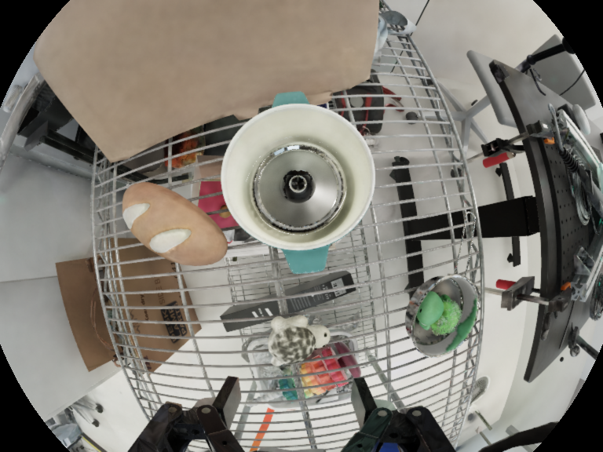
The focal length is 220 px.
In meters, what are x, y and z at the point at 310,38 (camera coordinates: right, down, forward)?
(0.010, -0.198, 0.177)

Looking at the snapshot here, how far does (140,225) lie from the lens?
171mm

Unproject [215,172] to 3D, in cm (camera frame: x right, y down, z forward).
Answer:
(-16.1, -10.1, 38.9)

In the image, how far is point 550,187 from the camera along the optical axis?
7.71 inches

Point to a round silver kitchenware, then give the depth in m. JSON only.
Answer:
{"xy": [296, 206], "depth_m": 0.221}

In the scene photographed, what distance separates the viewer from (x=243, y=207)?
20.9 centimetres

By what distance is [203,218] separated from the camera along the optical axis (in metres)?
0.191

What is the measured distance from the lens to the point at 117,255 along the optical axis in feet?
0.747

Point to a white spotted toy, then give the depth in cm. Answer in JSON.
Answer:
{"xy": [288, 345], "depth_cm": 18.4}

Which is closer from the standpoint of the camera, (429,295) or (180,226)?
(180,226)

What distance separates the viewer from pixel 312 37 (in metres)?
0.176

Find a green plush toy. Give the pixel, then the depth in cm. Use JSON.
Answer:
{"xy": [439, 310], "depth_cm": 18.7}

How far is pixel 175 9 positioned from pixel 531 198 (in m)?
0.612

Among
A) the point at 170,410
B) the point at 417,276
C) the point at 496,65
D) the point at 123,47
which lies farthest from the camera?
the point at 417,276

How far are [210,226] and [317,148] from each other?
133 mm

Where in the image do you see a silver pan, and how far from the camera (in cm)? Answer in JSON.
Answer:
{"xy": [457, 289], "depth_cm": 22.3}

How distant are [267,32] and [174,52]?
99 millimetres

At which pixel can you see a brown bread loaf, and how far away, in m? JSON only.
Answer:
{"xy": [181, 242], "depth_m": 0.176}

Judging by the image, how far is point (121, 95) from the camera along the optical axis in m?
0.161

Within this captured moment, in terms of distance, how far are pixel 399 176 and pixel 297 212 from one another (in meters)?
0.810

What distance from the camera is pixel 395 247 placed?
36.92 inches

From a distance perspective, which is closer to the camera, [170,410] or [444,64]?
[170,410]
